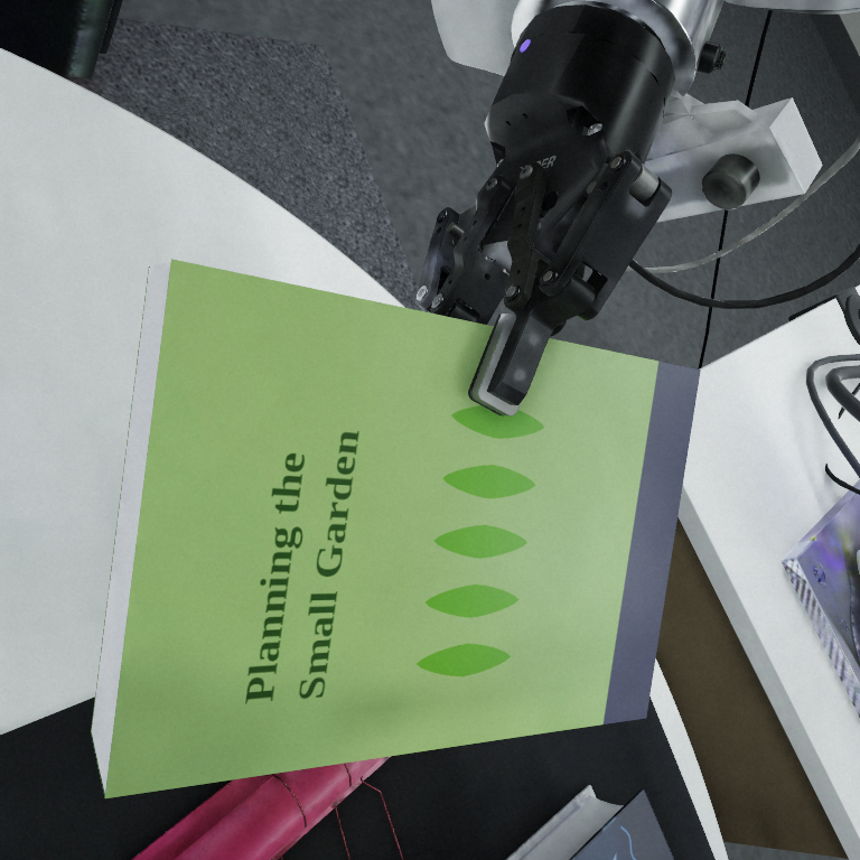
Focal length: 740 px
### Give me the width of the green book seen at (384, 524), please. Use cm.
~17.6 cm

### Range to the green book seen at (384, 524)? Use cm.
~28.3 cm

